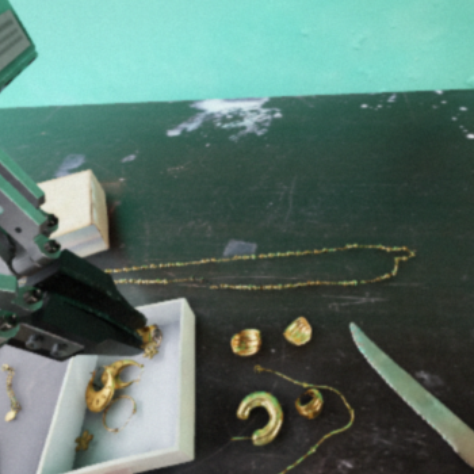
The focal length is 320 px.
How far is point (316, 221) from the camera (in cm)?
28.6
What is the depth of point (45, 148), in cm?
41.1
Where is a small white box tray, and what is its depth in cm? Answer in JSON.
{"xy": [172, 397], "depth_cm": 18.7}
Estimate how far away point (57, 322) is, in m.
0.123
